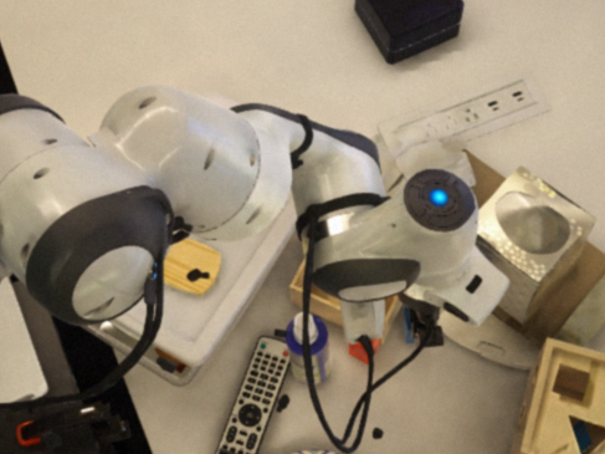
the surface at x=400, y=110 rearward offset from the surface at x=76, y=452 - 1.1 feet.
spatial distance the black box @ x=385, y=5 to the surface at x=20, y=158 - 2.9 feet.
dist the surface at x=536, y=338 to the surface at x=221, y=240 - 1.9 feet.
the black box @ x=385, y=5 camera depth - 5.2 feet.
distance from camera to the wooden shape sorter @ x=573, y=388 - 4.7 feet.
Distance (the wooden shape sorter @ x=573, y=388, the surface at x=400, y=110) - 1.5 feet.
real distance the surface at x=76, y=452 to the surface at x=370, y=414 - 1.2 feet.
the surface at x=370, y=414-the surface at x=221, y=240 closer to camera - The surface at x=221, y=240.
